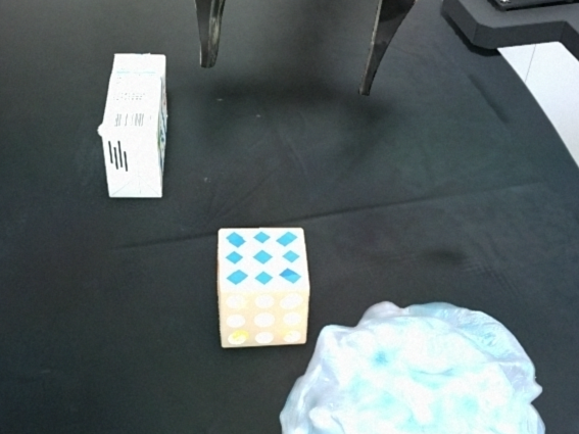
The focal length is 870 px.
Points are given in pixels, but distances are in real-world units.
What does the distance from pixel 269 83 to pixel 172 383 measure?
343 millimetres

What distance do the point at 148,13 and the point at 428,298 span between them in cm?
44.6

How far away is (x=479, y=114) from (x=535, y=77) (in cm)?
79.0

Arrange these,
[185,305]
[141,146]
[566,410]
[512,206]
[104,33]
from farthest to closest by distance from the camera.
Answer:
1. [104,33]
2. [512,206]
3. [141,146]
4. [185,305]
5. [566,410]

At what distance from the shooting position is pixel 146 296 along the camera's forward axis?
606 mm

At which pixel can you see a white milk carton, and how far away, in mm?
(141,97), 669 mm

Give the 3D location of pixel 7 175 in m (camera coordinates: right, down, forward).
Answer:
(-0.225, -0.033, 0.694)

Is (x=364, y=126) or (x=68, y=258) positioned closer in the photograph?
(x=68, y=258)

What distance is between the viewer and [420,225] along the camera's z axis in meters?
0.672

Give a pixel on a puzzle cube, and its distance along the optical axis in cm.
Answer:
(258, 282), 54.4 cm

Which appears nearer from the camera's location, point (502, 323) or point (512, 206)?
point (502, 323)

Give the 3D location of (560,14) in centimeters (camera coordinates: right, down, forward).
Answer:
(25.8, -19.3, 84.2)

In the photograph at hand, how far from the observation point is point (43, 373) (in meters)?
0.555

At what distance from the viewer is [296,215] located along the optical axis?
0.674m

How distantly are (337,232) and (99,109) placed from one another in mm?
249

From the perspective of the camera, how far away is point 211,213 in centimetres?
67.1

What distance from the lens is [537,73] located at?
1.509m

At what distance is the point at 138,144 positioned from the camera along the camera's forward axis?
64.6cm

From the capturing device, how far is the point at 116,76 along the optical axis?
68.9 cm
